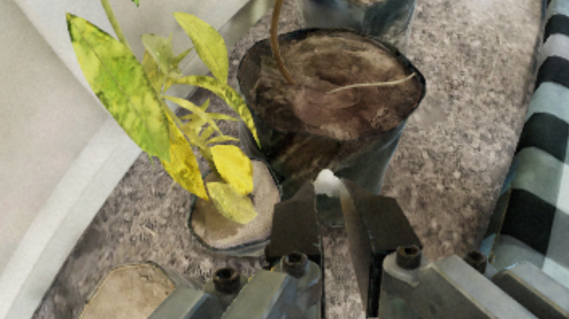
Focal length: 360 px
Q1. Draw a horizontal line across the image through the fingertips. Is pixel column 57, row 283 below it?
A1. Yes.

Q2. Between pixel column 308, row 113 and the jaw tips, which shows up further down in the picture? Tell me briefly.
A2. The jaw tips are further down in the picture.

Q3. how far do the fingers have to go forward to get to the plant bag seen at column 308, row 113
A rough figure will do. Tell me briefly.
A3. That'd be 13 cm.

